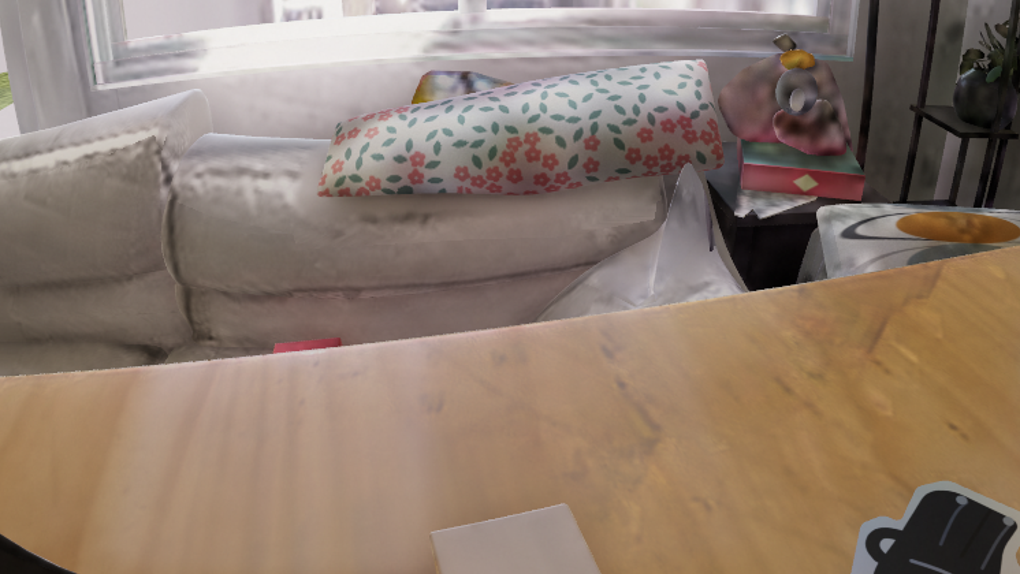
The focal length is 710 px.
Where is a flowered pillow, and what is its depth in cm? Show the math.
Pixel: (617, 112)
Endpoints: (324, 166), (715, 111)
Span in the image = sqrt((715 - 324)**2 + (166 - 111)**2) = 395 px
Real span ~ 69.4 cm
Depth = focal length * real span / span in the image = 710 * 69.4 / 395 = 124.7 cm
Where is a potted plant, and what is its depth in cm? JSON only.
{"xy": [978, 108], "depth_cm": 145.8}
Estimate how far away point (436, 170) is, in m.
1.170
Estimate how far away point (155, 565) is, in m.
0.126
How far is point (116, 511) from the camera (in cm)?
13.8
